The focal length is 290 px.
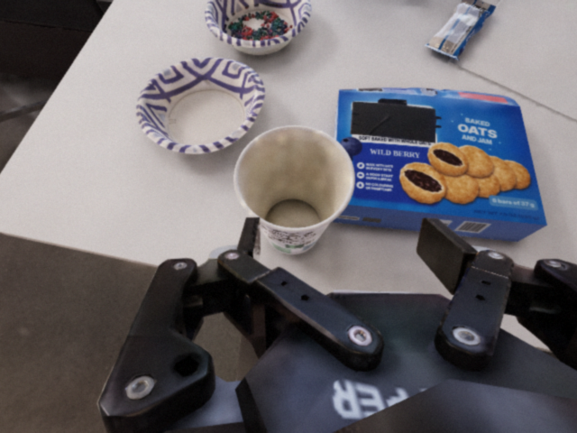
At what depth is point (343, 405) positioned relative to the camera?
62mm

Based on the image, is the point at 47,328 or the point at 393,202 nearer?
the point at 393,202

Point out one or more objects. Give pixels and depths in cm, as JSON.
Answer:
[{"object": "empty patterned bowl", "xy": [220, 99], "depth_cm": 38.9}, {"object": "paper cup", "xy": [312, 175], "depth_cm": 27.7}, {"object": "paper bowl", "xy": [298, 13], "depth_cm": 42.4}, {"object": "snack bar wrapper", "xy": [444, 41], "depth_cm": 40.8}]

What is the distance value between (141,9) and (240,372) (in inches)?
25.59

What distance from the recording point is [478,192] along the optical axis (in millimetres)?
289

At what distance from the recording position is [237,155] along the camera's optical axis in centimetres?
35.7

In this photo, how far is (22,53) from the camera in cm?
118.1

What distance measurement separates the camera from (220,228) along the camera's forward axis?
1.052 feet

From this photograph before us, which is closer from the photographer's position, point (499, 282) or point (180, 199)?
point (499, 282)

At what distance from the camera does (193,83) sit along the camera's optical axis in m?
0.386

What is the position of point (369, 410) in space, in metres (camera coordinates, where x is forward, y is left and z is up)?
(0.061, -0.016, -0.040)

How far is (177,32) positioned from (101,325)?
38.77 inches

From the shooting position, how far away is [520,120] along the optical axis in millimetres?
326

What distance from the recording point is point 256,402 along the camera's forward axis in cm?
6.2

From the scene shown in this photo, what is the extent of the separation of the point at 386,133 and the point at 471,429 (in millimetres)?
313

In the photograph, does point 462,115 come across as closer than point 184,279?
No

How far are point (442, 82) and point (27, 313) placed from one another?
138.9 centimetres

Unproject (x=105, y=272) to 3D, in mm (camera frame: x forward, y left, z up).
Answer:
(1062, 678, -208)
